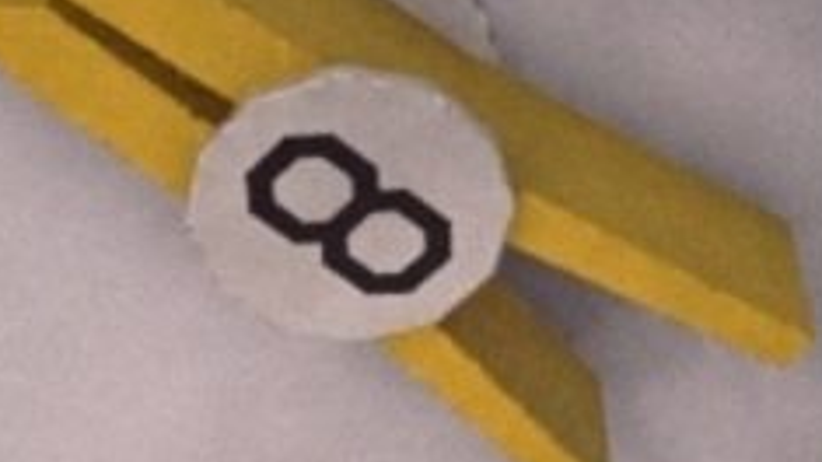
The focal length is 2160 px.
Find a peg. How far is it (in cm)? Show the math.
Location: (278, 71)
Endpoints: (265, 318), (489, 15)
Apparent size = sqrt((489 - 265)^2 + (318 - 15)^2) = 377 px
True size ≈ 3.2 cm
Distance = focal length * true size / apparent size = 2160 * 3.2 / 377 = 18.3 cm
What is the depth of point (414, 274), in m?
0.18
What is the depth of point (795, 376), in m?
0.21
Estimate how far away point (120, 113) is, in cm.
17.1
